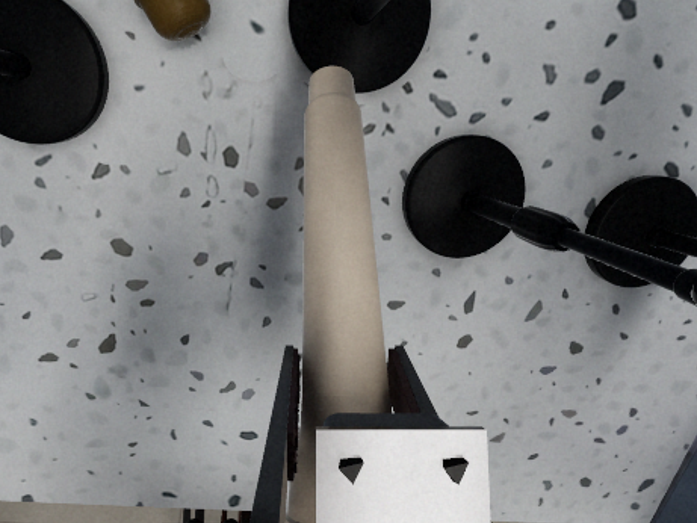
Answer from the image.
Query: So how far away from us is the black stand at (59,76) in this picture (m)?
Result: 0.301
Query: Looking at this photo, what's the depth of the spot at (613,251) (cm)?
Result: 22.9
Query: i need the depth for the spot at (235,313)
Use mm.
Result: 406
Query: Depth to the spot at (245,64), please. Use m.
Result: 0.340
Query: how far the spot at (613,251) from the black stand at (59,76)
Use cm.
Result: 38.3
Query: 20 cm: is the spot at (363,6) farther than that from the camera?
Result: Yes.
